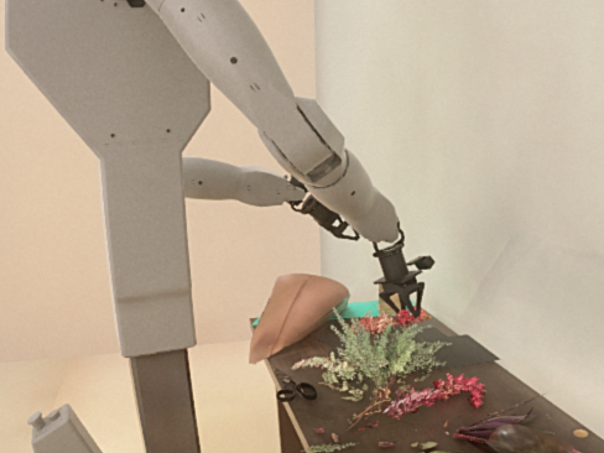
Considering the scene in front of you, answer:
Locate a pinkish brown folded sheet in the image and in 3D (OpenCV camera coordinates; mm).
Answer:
(286, 308), at (-37, 194, 1406)

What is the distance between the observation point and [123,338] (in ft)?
3.694

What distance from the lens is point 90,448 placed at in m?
1.172

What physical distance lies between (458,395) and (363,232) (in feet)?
1.221

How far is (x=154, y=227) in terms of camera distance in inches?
43.68

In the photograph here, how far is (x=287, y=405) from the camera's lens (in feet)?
3.581

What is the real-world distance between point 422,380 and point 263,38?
68.2 centimetres

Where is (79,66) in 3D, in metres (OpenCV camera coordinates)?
(-0.403, -0.294, 1.014)

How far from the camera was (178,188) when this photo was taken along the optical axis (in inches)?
43.96

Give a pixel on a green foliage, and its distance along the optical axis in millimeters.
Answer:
[396, 358], 1079 millimeters

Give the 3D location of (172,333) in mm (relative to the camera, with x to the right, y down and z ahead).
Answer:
(-259, 210, 1162)

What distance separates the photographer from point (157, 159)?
1094 millimetres

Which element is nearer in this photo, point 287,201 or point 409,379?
point 409,379

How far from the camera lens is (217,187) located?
146.4 centimetres

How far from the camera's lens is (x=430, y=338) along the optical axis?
1376mm

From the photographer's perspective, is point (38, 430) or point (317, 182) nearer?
point (317, 182)

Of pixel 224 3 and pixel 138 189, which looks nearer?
pixel 224 3

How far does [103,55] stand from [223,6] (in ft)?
0.978

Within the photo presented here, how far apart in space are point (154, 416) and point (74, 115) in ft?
2.062
